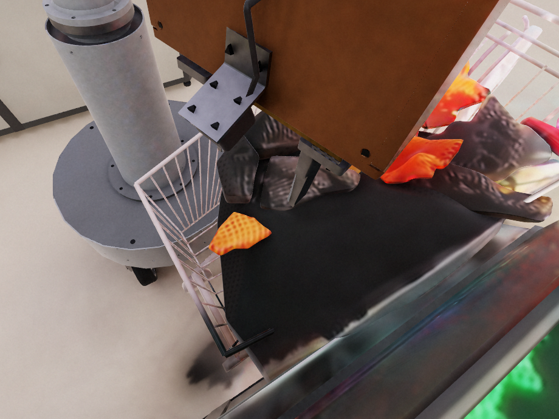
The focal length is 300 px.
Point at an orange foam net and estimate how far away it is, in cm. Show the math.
Location: (250, 231)
Edge pixels: (224, 253), (255, 218)
Span in the image = √((255 − 224)² + (253 − 218)²) = 47 px
Real span ≈ 6.0 cm
Distance from the camera = focal length × real span ÷ span in the image = 300 × 6.0 ÷ 47 = 38.3 cm
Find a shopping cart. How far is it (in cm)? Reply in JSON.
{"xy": [237, 355], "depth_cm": 78.2}
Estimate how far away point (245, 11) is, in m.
0.107
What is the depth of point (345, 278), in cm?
34.3
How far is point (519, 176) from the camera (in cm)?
46.5
